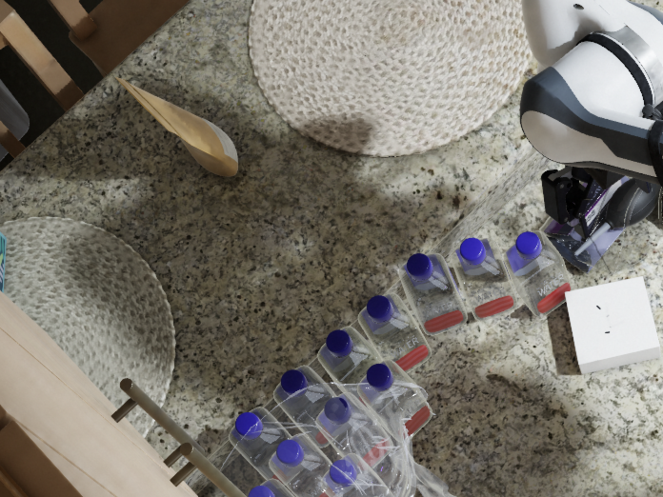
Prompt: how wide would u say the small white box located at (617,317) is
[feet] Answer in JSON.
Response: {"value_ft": 0.3}

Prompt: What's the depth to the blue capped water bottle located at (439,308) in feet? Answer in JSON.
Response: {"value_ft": 8.4}

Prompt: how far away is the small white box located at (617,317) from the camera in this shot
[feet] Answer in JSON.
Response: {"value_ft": 8.4}

